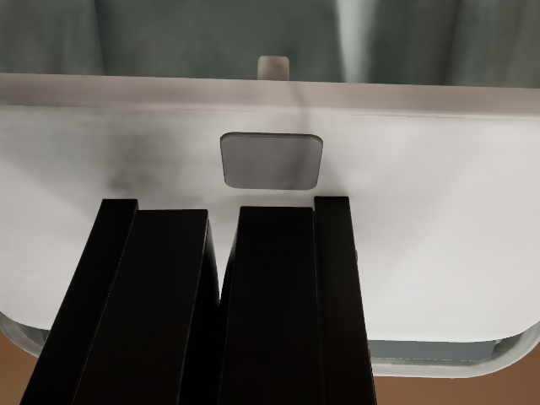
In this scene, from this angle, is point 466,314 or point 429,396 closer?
point 466,314

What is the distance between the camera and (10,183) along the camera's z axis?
3.46 inches

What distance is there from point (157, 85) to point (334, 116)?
0.83 inches

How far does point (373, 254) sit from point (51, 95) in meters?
0.062

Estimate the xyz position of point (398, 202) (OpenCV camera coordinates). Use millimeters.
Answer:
(19, 0, 91)

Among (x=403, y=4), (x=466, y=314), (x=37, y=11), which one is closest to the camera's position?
(x=466, y=314)

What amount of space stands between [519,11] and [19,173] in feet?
0.489

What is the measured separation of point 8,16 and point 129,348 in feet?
0.413

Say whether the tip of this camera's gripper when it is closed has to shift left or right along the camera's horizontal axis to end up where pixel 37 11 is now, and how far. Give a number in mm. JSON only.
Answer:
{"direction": "left", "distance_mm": 61}

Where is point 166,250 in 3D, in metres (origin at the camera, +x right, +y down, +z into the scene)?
(-0.013, 0.006, 0.079)

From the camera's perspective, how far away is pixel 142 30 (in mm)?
233

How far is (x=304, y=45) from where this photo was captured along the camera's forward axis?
0.235 meters

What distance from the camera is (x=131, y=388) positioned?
0.202ft

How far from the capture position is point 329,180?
0.279 ft

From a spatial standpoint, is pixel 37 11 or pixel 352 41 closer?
pixel 37 11

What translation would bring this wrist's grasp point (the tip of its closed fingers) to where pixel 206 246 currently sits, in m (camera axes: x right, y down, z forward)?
(-0.002, -0.003, -0.010)

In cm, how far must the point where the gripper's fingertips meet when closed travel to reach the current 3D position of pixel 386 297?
5.2

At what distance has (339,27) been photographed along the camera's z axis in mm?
230

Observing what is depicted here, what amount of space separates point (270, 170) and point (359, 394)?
0.033 m

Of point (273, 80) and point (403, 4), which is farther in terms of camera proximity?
point (403, 4)

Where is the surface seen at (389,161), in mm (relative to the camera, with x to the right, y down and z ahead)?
(16, -5, 80)

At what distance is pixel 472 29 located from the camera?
0.212m

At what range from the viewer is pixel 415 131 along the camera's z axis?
0.241 feet

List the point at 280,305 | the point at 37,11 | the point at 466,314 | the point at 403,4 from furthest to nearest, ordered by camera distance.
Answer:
the point at 403,4 > the point at 37,11 > the point at 466,314 > the point at 280,305

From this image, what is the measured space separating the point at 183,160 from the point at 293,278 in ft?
0.071

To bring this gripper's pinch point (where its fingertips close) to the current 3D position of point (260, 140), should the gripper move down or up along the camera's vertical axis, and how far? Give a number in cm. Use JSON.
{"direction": "up", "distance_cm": 1.7}

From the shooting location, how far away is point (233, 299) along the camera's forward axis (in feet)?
0.235
